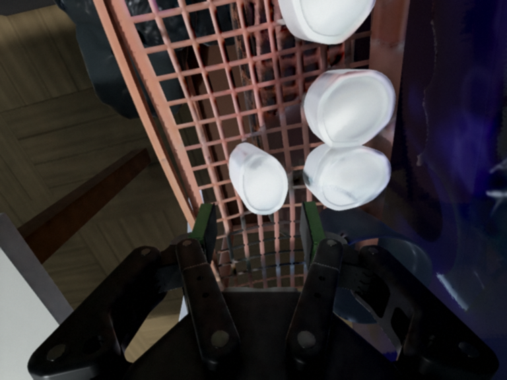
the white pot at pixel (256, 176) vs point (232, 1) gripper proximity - the white pot at pixel (256, 176)
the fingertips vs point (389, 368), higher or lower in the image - higher
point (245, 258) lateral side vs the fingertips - left
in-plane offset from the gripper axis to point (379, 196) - right by 4.6 inches / down by 0.7 inches
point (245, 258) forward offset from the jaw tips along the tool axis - 3.2 inches
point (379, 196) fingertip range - 5.2 inches
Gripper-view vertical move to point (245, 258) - down
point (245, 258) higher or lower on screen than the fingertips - lower
